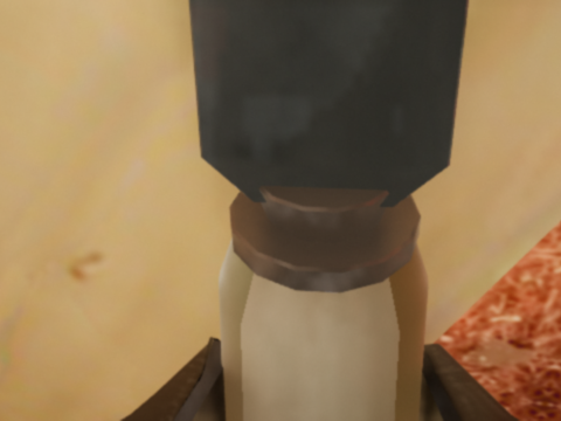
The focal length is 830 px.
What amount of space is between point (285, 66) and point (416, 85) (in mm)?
15

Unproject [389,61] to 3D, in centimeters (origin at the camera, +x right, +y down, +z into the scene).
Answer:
(1.3, -1.7, 9.4)

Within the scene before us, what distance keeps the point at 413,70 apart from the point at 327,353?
1.48 inches

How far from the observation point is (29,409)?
0.574 ft

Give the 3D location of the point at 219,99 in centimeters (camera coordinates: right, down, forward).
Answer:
(-0.7, -1.3, 9.9)

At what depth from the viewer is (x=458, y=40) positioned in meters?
0.092

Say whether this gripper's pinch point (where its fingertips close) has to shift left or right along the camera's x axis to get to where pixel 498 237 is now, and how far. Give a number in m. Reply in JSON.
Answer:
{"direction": "right", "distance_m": 0.030}

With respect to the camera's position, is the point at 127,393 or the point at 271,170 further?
the point at 127,393

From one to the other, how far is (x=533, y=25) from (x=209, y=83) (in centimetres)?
4.8

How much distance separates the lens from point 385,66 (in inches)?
3.73

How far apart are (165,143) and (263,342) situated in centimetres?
3.9

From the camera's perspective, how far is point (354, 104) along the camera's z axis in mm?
98

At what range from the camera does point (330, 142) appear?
0.331ft

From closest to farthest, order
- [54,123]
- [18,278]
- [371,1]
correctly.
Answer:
[371,1] < [54,123] < [18,278]

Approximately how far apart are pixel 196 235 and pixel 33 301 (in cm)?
3.6

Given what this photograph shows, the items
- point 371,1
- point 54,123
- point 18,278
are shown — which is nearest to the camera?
point 371,1

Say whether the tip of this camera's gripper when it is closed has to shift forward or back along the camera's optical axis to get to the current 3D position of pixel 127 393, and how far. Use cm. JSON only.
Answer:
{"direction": "forward", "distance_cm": 3.0}

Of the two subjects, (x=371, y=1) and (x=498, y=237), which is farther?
(x=498, y=237)

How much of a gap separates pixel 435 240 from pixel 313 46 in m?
0.056

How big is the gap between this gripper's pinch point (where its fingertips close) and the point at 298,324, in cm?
3.6

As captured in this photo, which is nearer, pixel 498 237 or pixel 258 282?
pixel 258 282

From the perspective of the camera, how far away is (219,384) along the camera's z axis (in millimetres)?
119

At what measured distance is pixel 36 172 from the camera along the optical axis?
0.447ft

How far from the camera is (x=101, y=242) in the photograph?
5.70 inches

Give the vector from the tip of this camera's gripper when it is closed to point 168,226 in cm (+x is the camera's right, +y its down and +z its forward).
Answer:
(-2.6, -1.9, 0.1)

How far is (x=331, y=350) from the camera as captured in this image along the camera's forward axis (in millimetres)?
106

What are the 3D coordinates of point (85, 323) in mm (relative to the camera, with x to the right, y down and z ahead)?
(-37, 21, 158)
